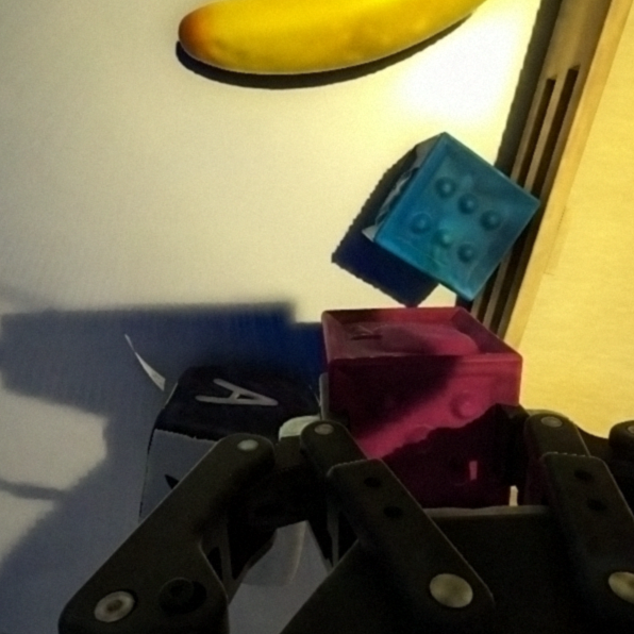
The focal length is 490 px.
> The spot at pixel (495, 112) closer than 0.44 metres to the lens? True or false?
True
> Estimate the real-world distance between the spot at pixel (195, 218) and the spot at pixel (68, 483).
0.186 metres
> how far between the blue toy block at (451, 242) and the spot at pixel (164, 32)
0.173 metres
